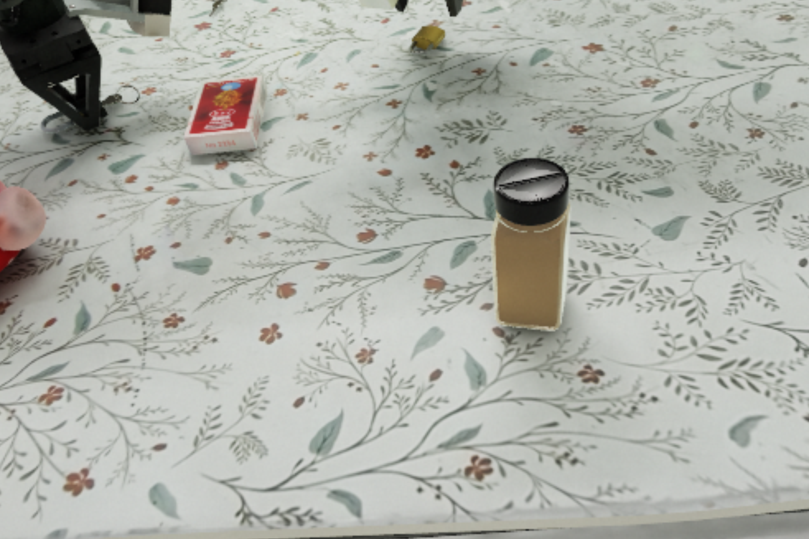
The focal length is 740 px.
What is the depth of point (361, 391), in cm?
46.1
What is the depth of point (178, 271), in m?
0.55
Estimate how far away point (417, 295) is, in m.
0.51
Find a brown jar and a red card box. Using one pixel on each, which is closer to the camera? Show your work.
Brown jar: pixel (526, 294), depth ≈ 45.1 cm
Red card box: pixel (229, 104), depth ≈ 65.0 cm
Compare the depths: 45.1 < 65.0
Closer to the camera: brown jar
